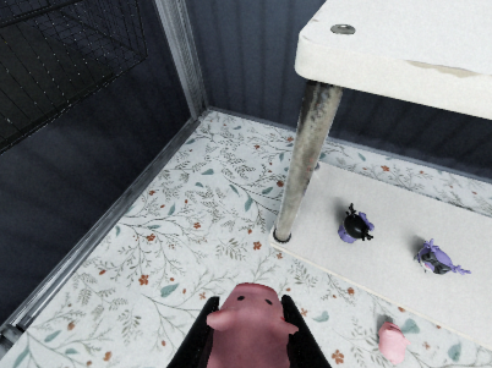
In the gripper's forward direction, the gap from the tips to the purple plastic toy at (430,258) measures 148 millimeters.
Laterally, the purple plastic toy at (430,258) lies away from the gripper tips by 236 millimeters to the right.
